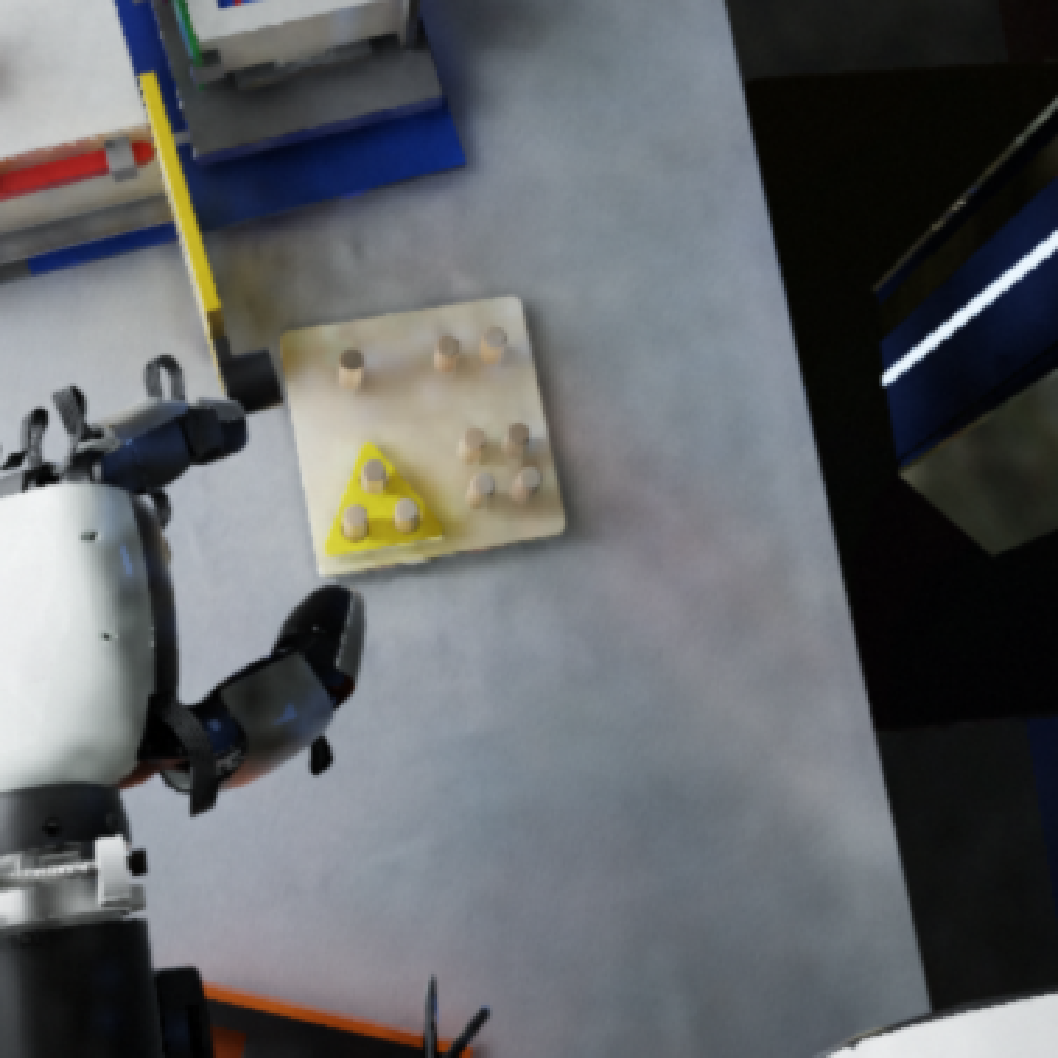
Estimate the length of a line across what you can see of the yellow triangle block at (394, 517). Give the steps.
Actual size: about 4.5 cm
Opposite edges: (341, 497), (441, 535)
Size in pixels = sqrt((441 - 341)^2 + (535 - 497)^2) = 107 px
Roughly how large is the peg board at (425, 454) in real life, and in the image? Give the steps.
Actual size: about 10.9 cm
Opposite edges: (401, 313), (444, 559)
Size in pixels = sqrt((444 - 401)^2 + (559 - 313)^2) = 250 px
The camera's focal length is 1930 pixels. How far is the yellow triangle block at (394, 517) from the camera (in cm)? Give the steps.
Distance from the camera = focal length * actual size / size in pixels = 1930 * 4.5 / 107 = 81.2 cm
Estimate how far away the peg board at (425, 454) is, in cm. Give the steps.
Distance from the camera = focal length * actual size / size in pixels = 1930 * 10.9 / 250 = 84.1 cm
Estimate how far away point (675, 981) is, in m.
0.800
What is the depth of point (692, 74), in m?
0.894
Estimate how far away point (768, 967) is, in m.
0.806
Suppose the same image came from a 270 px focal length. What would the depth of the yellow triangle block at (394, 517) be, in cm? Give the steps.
Distance from the camera = focal length * actual size / size in pixels = 270 * 4.5 / 107 = 11.4 cm
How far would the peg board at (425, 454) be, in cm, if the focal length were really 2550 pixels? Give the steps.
Distance from the camera = focal length * actual size / size in pixels = 2550 * 10.9 / 250 = 111.2 cm
